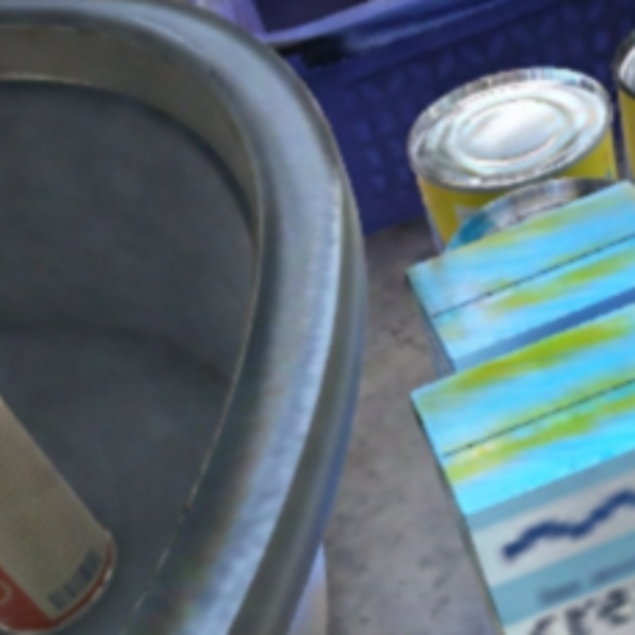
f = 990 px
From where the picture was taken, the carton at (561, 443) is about 18.1 cm away.
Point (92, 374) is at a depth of 45.4 cm.
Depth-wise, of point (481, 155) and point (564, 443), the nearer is point (564, 443).
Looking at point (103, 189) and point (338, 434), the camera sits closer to point (338, 434).
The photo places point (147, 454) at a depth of 40.3 cm.
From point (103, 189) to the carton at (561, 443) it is 28.3 cm.
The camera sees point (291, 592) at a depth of 16.3 cm.
